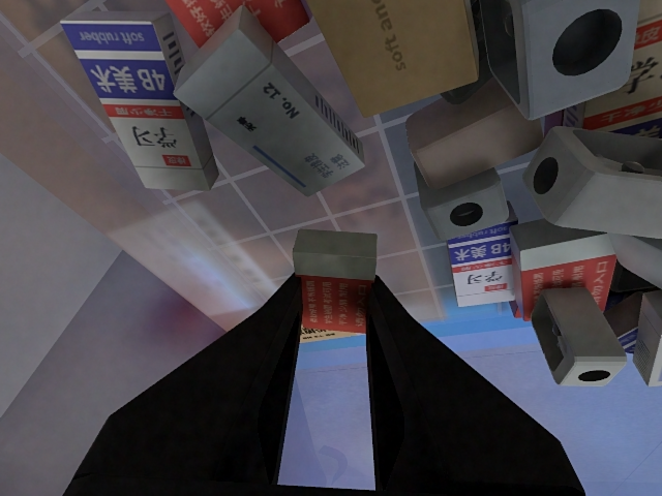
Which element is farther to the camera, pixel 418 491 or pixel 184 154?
pixel 184 154

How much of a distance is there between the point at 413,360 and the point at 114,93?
10.3cm

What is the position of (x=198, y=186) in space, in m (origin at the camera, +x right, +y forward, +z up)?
(-0.045, 0.109, 0.021)

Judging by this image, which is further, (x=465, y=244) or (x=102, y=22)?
(x=465, y=244)

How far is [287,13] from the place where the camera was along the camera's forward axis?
0.231 ft

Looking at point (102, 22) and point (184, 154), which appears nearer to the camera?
point (102, 22)

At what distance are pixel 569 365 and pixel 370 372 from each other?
6.0 centimetres

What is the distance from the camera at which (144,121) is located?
3.68 inches

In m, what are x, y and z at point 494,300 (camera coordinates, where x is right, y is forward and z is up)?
(0.072, 0.140, -0.023)

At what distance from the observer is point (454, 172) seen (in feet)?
0.277

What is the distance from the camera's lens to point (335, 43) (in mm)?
65

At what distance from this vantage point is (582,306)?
10.5 cm

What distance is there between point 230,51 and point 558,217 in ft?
0.255

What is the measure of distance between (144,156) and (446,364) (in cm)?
10.5

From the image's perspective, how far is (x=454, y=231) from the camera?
0.091 m

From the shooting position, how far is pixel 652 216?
0.066 meters

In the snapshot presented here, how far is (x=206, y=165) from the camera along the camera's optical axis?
106 mm
